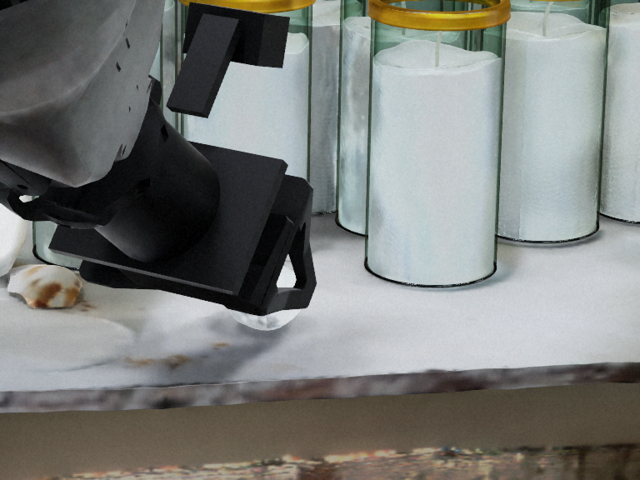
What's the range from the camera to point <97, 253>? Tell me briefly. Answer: I'd say 108.0 centimetres.
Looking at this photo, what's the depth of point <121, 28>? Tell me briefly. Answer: 75.5 centimetres or so.
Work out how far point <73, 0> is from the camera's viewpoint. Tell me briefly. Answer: Roughly 67.1 centimetres from the viewpoint.
